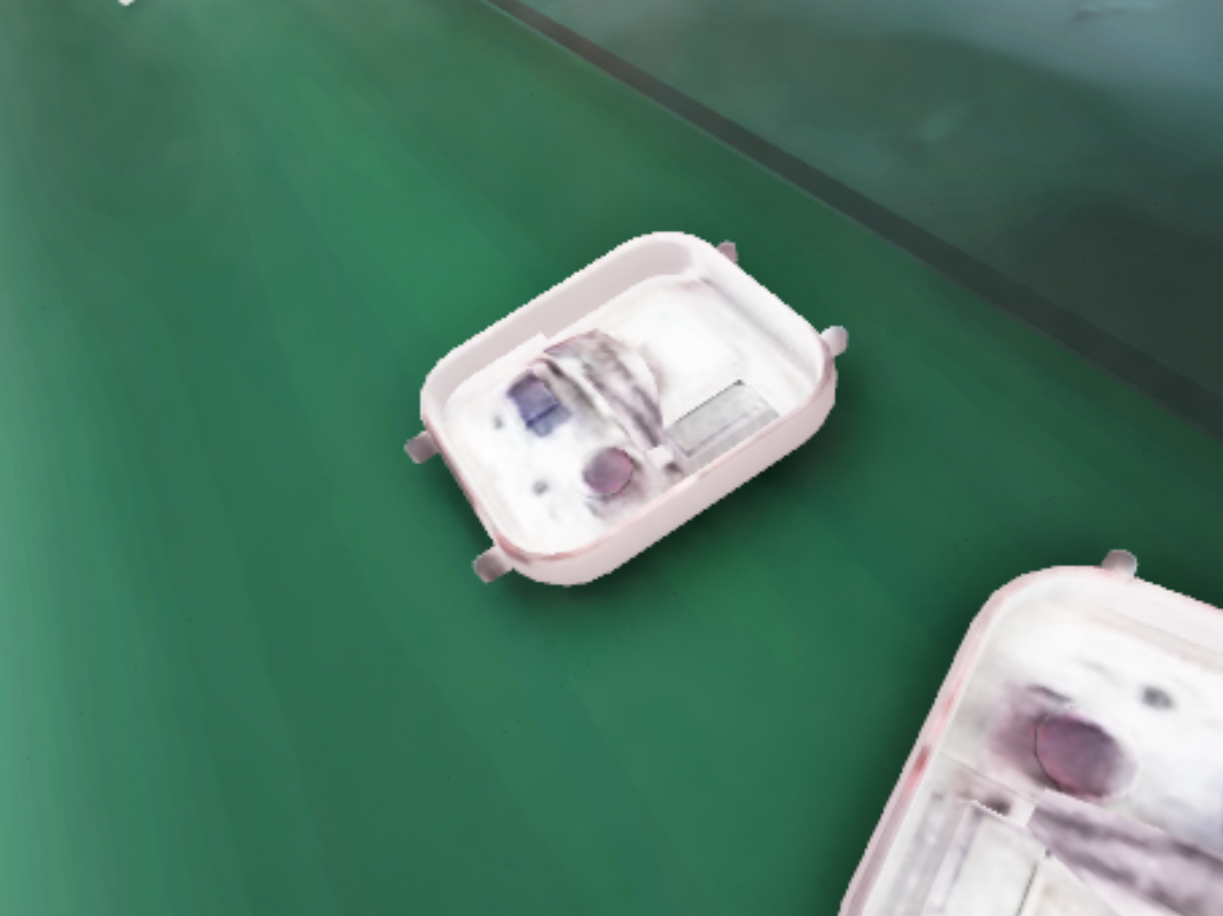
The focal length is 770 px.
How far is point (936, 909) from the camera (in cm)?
6.1
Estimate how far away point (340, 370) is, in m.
0.126
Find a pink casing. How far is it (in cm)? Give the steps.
Location: (696, 359)
Endpoints: (469, 503), (775, 298)
Span in pixels = √((775 - 469)² + (503 - 298)²) = 368 px
Real span ≈ 4.6 cm
Distance = focal length × real span / span in pixels = 770 × 4.6 / 368 = 9.6 cm
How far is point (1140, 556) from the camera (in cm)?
7.7
